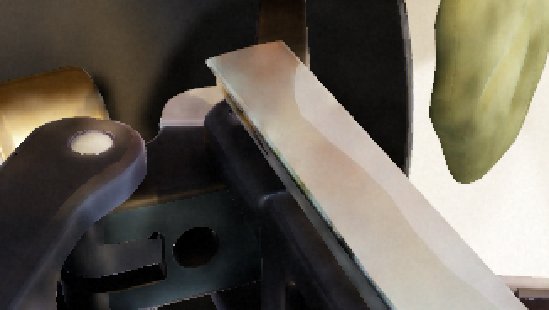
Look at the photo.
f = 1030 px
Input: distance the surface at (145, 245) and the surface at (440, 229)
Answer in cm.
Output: 4.3 cm
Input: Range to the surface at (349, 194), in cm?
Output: 9.4 cm
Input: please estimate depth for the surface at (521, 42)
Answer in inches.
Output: 6.4 in
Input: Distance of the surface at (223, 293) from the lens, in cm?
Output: 12.9 cm
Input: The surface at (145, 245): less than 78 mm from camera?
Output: No
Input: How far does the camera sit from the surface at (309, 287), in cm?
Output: 9.5 cm
